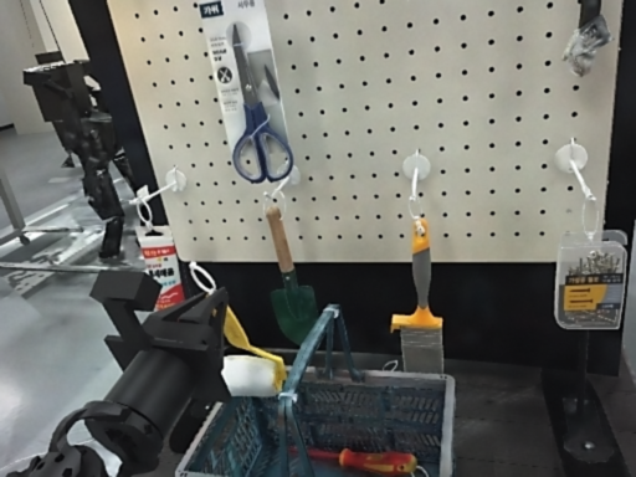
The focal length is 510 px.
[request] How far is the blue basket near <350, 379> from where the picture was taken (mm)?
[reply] 686 millimetres
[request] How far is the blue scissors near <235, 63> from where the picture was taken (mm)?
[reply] 559 millimetres
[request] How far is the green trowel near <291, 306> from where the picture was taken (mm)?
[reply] 693 millimetres
